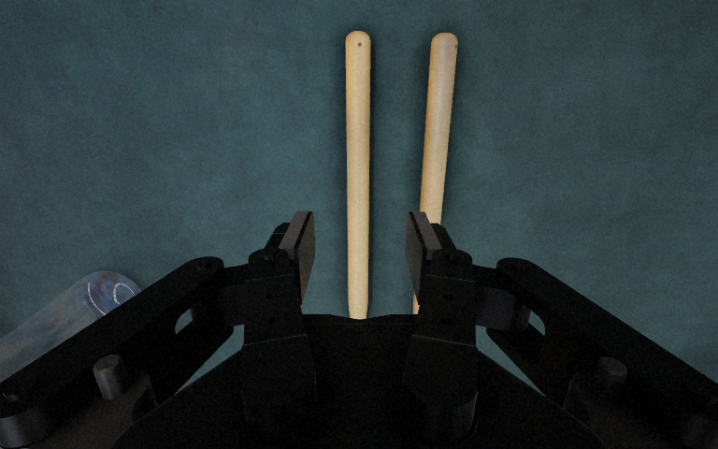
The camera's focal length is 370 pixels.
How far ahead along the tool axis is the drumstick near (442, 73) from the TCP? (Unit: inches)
4 inches.

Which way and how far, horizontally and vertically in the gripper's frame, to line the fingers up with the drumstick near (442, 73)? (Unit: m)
Right: 0.05 meters; up: 0.06 meters.

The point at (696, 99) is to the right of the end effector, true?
Yes.

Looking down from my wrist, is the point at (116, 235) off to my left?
Yes.

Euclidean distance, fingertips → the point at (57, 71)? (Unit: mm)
233 millimeters.

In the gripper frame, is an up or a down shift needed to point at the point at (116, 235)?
Down.

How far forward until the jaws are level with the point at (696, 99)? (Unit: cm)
11 centimeters.

